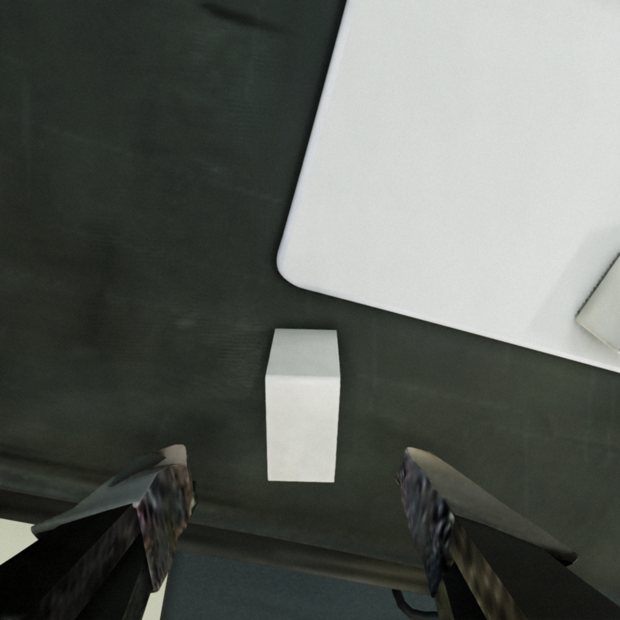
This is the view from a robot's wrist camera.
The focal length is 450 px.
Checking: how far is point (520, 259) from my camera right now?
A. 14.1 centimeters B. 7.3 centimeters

A

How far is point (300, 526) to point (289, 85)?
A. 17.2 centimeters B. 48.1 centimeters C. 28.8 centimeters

A

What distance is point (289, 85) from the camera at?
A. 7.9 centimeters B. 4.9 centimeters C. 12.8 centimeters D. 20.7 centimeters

C

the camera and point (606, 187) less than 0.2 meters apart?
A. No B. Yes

B

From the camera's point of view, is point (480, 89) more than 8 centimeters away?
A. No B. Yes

B

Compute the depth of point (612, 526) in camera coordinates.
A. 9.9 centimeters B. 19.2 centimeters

B

